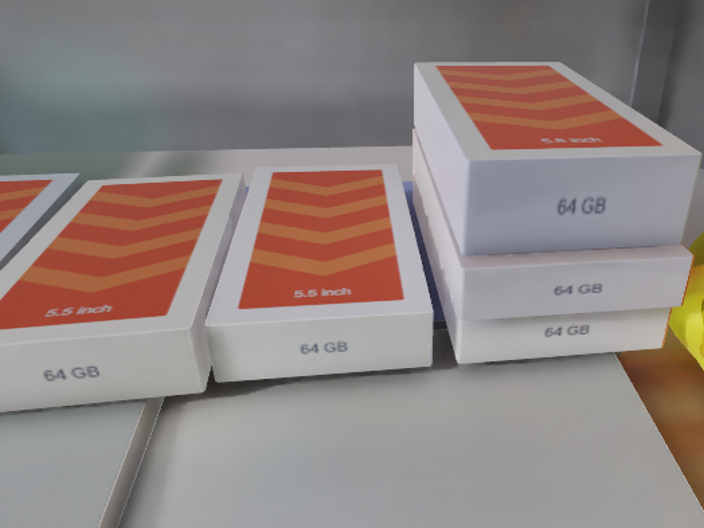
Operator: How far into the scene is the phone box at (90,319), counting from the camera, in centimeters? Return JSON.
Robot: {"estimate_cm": 21.8}
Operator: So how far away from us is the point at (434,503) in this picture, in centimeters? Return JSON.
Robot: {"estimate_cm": 18.0}
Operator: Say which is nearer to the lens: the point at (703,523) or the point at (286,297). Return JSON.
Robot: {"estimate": "point at (703,523)"}
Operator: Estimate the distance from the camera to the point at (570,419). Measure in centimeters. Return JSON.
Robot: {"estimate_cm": 20.0}
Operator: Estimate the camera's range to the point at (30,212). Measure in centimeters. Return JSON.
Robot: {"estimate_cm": 30.0}
